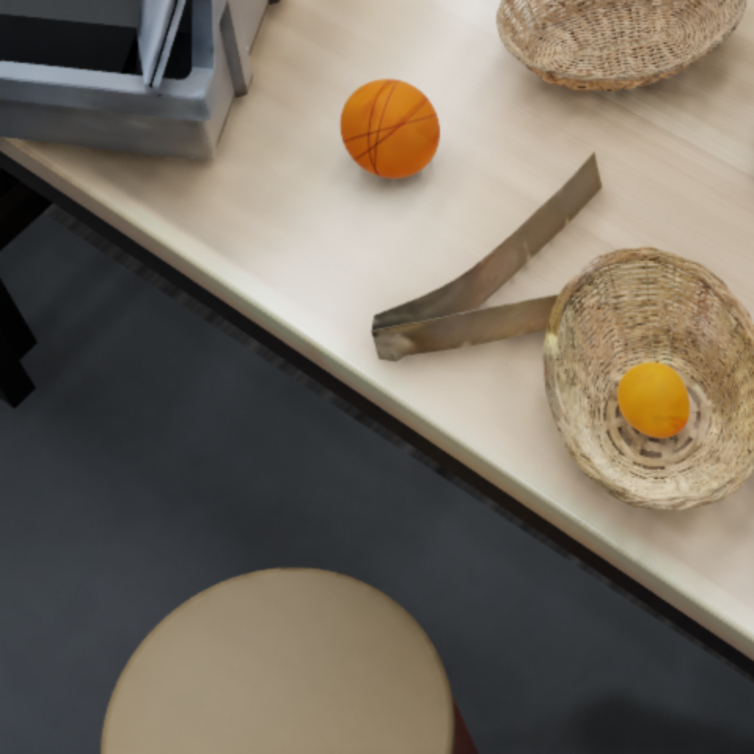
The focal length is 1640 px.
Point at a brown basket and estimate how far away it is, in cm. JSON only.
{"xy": [614, 82], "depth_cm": 145.5}
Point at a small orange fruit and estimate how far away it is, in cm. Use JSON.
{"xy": [646, 398], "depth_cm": 126.8}
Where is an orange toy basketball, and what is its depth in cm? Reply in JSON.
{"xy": [388, 145], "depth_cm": 140.8}
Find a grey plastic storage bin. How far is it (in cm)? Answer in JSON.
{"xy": [225, 68], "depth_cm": 148.5}
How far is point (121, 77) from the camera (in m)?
1.397
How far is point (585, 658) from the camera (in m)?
2.279
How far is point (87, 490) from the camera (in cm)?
248.2
